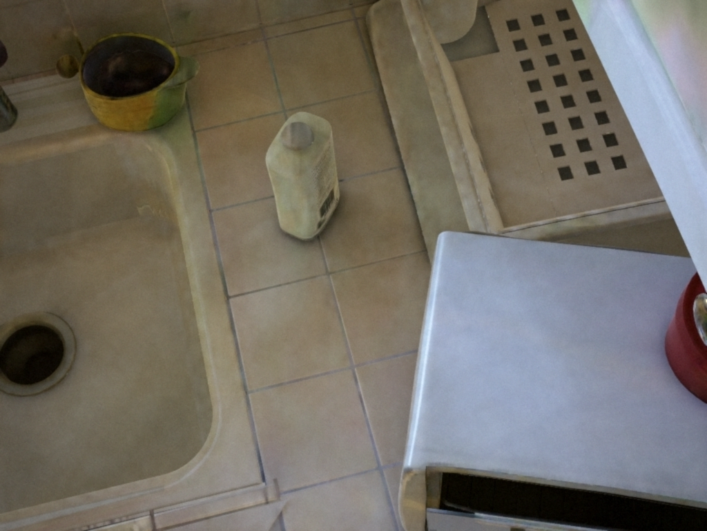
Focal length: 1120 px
What's the length of the vector from the white soap bottle at (311, 148) to the white dish rack at (522, 192) (cm)?

About 24.8 centimeters.

What's the as-the-crow-flies distance from pixel (467, 104) to pixel (434, 379) (cm)?

About 45.8 centimeters.

What's the z-distance of pixel (396, 23) from the camera (cm)?

About 135.7 centimeters.

Give me the range from the camera to the white soap bottle at (311, 148). Give it in cm.

About 111.4 centimeters.

How far is pixel (552, 249) from me, looking through this camera (cm)?

About 97.1 centimeters.

From where this photo was taken, how far away is the white dish rack at (522, 192) (cm)?

About 121.4 centimeters.

Find the distance between pixel (434, 379) and the camera. Give it in cm.

About 91.7 centimeters.

Tell me how far into the scene pixel (622, 503) sits, measured from the camera. Give it in cm.

About 103.6 centimeters.

